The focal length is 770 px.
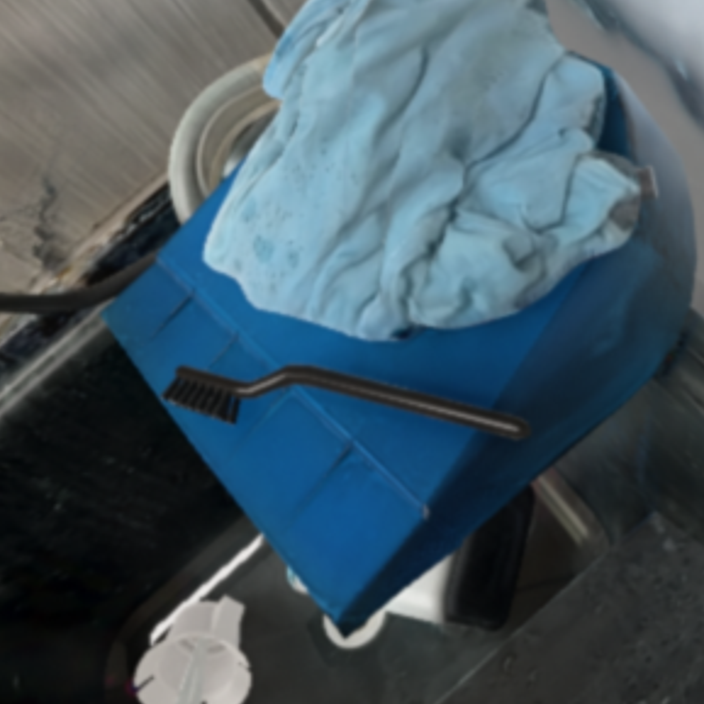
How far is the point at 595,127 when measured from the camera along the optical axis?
280 mm

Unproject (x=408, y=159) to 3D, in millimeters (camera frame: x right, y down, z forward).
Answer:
(21, -68, 270)

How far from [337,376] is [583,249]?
103 mm

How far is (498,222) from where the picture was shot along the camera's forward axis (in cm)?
26.4

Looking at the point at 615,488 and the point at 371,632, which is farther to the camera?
the point at 371,632

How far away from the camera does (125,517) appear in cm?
63.9

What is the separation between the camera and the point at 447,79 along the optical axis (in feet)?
0.901

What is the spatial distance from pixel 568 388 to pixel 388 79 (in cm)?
13.1

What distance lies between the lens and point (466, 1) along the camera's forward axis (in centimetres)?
29.7

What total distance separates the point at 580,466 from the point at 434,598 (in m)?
0.129

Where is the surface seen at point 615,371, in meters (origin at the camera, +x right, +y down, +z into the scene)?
(0.106, 0.008, 0.294)

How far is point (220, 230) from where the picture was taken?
0.315m

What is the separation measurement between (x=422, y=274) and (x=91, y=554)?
477mm

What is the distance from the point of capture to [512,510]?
53.3 cm

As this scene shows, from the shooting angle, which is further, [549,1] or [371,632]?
[371,632]

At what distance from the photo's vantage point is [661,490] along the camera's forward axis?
1.279ft

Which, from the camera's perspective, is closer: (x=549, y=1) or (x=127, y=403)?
(x=549, y=1)
